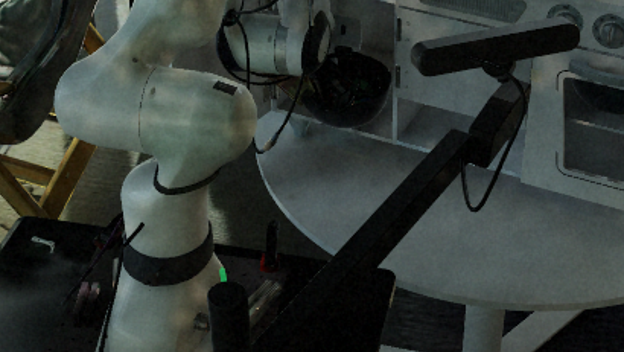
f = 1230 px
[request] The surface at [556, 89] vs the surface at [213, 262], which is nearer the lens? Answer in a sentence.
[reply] Between the surface at [556, 89] and the surface at [213, 262], the one closer to the camera is the surface at [213, 262].
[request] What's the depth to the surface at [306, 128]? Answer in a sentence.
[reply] The surface at [306, 128] appears at a camera distance of 8 feet.
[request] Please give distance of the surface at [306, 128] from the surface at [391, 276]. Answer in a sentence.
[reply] As the crow flies, the surface at [306, 128] to the surface at [391, 276] is 2 feet.
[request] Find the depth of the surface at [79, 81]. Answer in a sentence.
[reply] Seen from the camera, the surface at [79, 81] lies at a depth of 5 feet.
